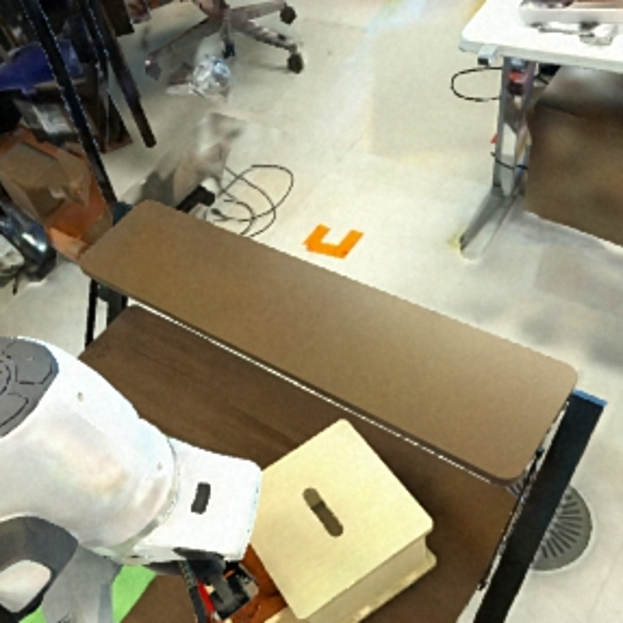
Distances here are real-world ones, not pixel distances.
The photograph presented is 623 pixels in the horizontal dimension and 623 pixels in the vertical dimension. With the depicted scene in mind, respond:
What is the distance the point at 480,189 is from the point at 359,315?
1452 mm

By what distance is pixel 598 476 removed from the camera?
1.430 metres

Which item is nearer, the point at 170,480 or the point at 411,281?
the point at 170,480

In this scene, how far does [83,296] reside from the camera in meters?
2.057

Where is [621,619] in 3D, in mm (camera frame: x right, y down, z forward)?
(599, 596, 1238)

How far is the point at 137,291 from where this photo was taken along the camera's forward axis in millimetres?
828

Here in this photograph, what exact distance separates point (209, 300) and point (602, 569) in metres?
1.024

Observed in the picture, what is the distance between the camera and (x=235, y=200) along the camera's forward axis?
2.231 metres

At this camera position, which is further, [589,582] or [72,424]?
[589,582]

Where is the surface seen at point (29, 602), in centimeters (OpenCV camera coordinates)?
(-15.7, 16.2, 34.5)

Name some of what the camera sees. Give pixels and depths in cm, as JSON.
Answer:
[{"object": "wooden box", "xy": [315, 541], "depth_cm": 59.5}]

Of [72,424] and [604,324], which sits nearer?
[72,424]

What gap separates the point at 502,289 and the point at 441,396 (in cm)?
121.9

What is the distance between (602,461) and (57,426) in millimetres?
1401

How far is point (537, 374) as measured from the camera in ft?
2.159

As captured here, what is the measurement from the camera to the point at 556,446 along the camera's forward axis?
0.651 meters

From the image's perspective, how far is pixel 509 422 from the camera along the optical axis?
0.627m

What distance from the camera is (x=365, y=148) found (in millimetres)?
2291
